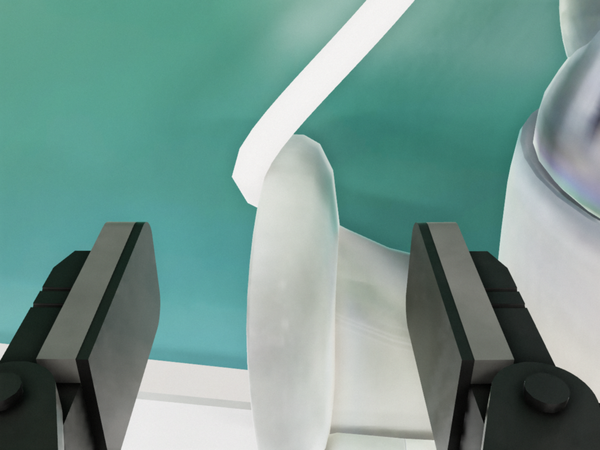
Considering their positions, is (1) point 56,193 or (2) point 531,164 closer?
(2) point 531,164

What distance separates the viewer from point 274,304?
11.3cm

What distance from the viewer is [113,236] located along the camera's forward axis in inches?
4.36

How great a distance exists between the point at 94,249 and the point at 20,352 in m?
0.021

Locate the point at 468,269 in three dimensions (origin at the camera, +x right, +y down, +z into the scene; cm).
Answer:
(2.5, 0.7, 10.3)

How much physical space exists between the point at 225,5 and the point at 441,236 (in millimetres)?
81

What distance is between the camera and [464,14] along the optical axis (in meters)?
0.158

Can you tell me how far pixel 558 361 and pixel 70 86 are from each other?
126 millimetres

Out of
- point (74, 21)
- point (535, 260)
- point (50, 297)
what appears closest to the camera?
point (50, 297)

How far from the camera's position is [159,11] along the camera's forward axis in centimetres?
15.8

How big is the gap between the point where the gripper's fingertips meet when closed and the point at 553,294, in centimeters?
4.8

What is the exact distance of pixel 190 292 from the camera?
0.193m

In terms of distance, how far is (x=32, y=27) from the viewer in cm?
16.0

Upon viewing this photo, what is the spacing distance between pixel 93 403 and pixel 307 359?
3.9cm

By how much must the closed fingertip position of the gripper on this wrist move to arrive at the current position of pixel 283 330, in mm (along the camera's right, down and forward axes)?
(0, 8, -6)

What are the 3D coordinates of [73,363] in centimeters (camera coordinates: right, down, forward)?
(-2.9, 1.7, 8.6)

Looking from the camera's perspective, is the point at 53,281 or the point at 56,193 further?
the point at 56,193

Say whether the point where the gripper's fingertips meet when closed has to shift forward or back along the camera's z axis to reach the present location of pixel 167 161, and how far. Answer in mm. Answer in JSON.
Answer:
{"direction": "forward", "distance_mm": 56}

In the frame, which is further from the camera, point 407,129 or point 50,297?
point 407,129

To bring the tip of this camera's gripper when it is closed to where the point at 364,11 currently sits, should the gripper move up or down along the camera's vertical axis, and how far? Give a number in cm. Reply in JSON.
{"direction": "up", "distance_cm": 4.9}

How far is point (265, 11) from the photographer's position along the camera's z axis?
0.158 m

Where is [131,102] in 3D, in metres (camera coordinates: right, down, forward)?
(-0.042, -0.030, 0.168)

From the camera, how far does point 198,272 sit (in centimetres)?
19.0

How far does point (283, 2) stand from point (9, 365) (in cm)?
10.6

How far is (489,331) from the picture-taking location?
0.090m

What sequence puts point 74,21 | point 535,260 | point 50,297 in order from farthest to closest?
point 74,21 > point 535,260 > point 50,297

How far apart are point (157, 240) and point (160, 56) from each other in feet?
0.164
